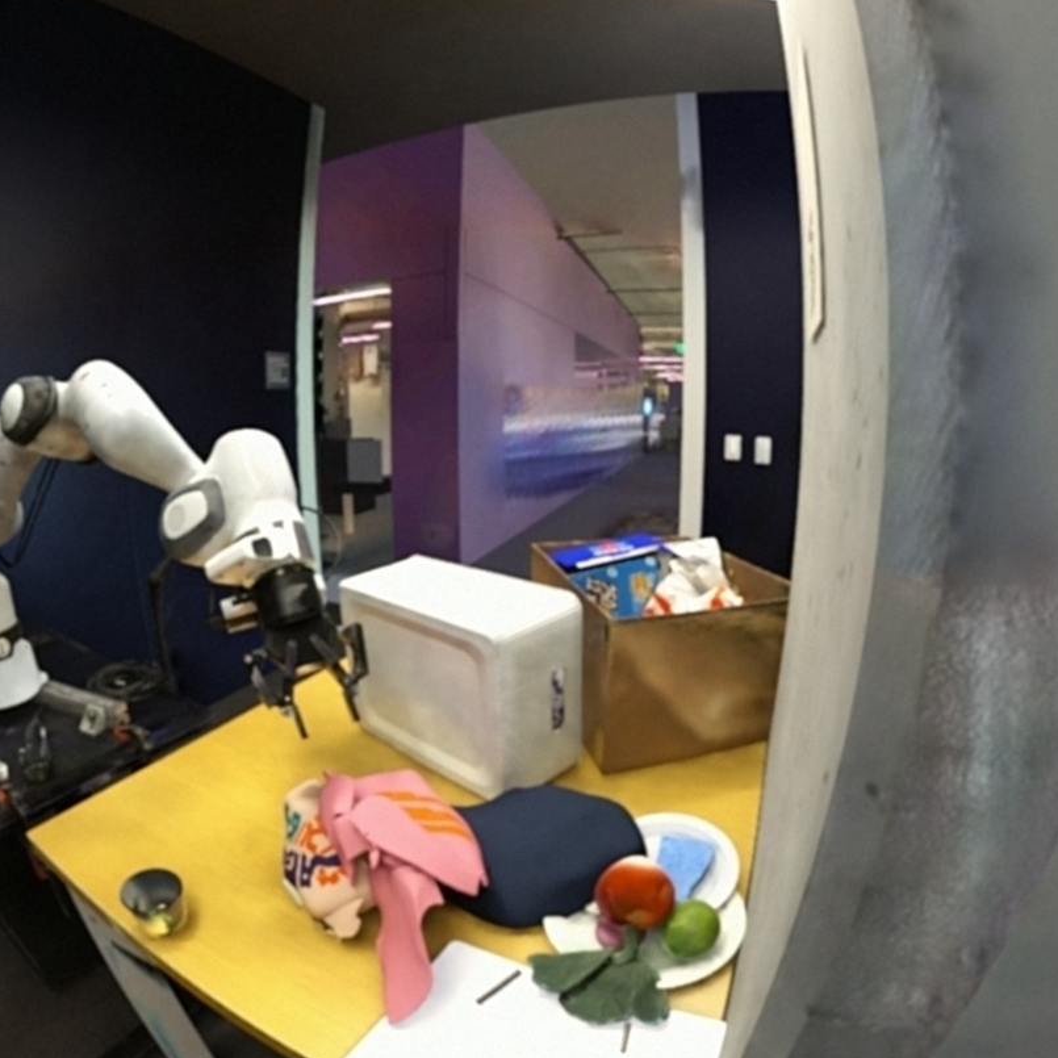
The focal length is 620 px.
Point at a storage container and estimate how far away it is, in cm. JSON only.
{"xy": [435, 674], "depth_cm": 86.2}
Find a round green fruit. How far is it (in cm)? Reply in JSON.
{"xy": [689, 943], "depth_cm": 51.7}
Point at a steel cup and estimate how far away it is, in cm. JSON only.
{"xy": [171, 914], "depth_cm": 50.0}
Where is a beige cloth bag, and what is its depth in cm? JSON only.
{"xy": [301, 844], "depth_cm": 58.4}
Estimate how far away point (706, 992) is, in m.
0.488
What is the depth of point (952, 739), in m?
0.177
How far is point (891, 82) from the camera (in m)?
0.154
